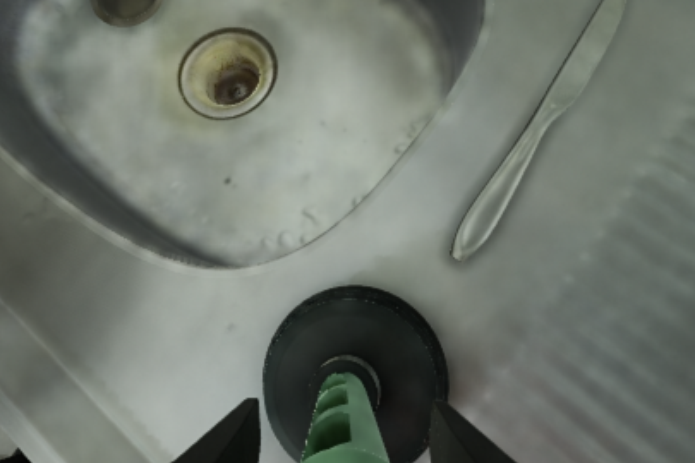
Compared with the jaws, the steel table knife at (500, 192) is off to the right.
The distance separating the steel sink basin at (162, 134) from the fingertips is 35.0 centimetres.
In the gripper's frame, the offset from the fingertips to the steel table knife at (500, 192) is 8.4 centimetres right, 2.0 centimetres up and 14.8 centimetres forward.
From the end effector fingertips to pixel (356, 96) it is 31.5 centimetres.
